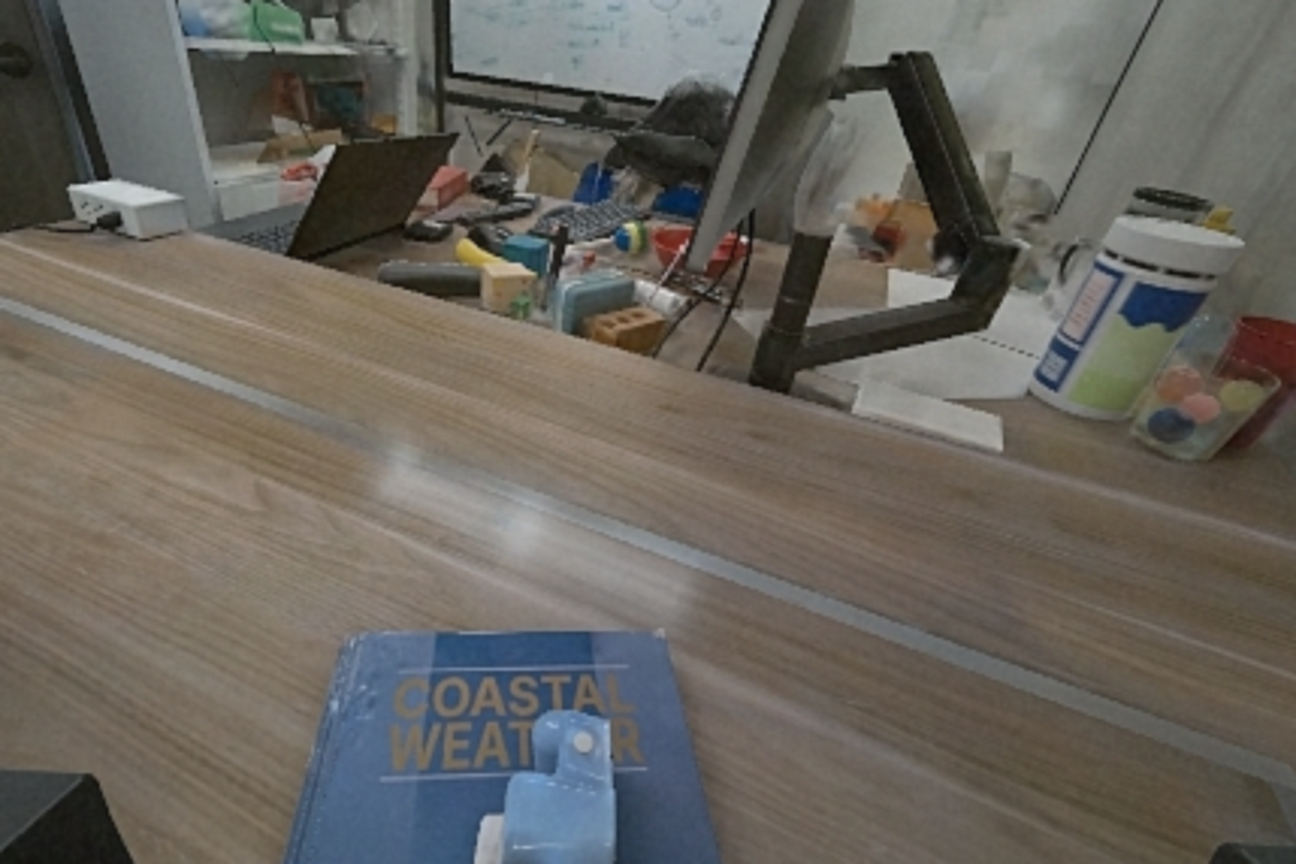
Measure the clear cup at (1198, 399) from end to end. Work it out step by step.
Actual span ~ 13.0 cm
Edges: (1151, 450), (1236, 359)
Span in pixels = sqrt((1236 - 1151)**2 + (450 - 359)**2) = 125 px
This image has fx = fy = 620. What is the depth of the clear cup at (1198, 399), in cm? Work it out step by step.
Distance from the camera = focal length * actual span / span in pixels = 620 * 13.0 / 125 = 64.5 cm
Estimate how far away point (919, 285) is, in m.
1.108
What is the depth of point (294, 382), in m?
0.554
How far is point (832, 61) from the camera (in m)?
0.690
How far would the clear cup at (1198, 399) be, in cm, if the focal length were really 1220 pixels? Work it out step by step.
Distance from the camera = focal length * actual span / span in pixels = 1220 * 13.0 / 125 = 126.9 cm
